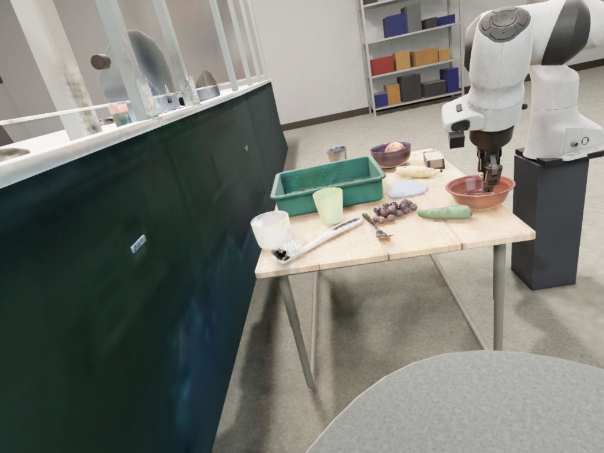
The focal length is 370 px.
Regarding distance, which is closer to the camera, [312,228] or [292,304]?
[292,304]

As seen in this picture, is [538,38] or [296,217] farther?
[296,217]

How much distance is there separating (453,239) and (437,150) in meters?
0.604

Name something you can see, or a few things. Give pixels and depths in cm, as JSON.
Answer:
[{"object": "light green cup", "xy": [331, 209], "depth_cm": 95.1}, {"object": "dark purple grapes", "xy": [385, 211], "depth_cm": 91.4}, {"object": "green vegetable", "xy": [459, 210], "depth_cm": 84.3}]

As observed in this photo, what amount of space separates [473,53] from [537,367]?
0.473 meters

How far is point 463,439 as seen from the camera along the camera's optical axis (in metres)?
0.315

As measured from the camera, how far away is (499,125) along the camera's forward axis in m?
0.641

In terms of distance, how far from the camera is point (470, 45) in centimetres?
62.4

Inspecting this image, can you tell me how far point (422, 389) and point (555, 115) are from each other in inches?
39.58

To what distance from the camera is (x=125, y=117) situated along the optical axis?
973 millimetres

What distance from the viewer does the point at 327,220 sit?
3.190ft

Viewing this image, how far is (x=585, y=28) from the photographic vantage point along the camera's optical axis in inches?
22.54

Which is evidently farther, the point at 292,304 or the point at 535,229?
the point at 535,229

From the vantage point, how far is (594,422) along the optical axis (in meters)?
0.307

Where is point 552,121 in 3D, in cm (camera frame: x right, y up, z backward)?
(70.8, 29.6, -104.0)

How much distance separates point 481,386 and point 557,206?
3.259 ft

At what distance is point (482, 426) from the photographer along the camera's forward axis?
322mm

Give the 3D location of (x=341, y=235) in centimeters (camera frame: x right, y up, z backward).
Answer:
(9.8, -2.3, -90.9)
